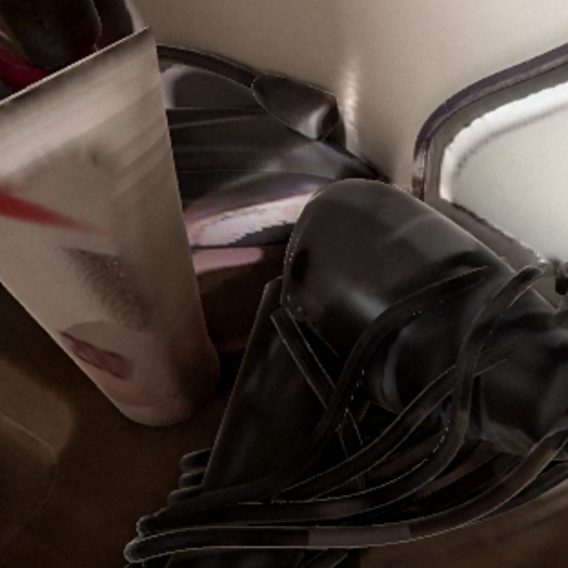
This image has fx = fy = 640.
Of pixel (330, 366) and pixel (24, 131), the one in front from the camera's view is pixel (24, 131).
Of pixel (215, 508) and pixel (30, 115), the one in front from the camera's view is pixel (30, 115).
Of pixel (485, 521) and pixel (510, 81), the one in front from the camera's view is pixel (510, 81).
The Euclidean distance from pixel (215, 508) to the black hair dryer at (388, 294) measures 10 cm.
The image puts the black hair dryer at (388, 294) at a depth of 23 cm.
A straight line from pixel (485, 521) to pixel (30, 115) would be 22 cm long.
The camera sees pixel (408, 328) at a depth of 23 cm.
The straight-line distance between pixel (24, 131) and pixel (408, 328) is 13 cm.
